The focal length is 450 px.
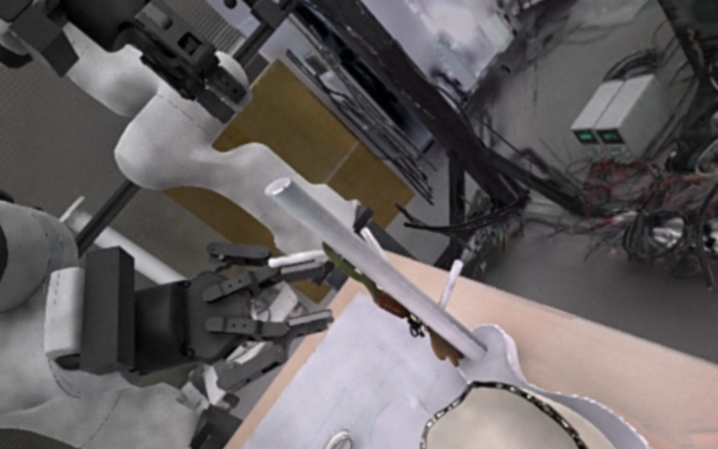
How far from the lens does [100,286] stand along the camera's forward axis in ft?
1.09

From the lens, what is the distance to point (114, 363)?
12.22 inches

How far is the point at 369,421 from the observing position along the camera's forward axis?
1.614 ft

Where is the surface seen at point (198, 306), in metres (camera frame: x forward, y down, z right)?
(0.394, 0.072, -0.140)

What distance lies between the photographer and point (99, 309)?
32.6 centimetres

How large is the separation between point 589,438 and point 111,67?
802 millimetres

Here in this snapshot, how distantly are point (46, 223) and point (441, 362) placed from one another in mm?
396

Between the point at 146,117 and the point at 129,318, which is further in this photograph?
the point at 146,117

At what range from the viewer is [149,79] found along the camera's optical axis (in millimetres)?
727

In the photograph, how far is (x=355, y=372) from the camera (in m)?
0.57

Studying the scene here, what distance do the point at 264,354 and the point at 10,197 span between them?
3.456 feet

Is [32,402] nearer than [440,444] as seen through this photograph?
No

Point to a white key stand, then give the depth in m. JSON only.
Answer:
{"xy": [489, 344], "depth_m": 0.418}

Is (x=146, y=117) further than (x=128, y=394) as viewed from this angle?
No

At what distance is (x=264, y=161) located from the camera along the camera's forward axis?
2.478ft

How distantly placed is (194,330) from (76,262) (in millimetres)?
146

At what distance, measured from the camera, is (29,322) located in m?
0.36

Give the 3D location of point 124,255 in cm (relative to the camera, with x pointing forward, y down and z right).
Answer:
(35.3, 2.5, -18.3)

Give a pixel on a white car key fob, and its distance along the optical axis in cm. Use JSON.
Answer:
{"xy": [336, 438], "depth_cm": 46.2}
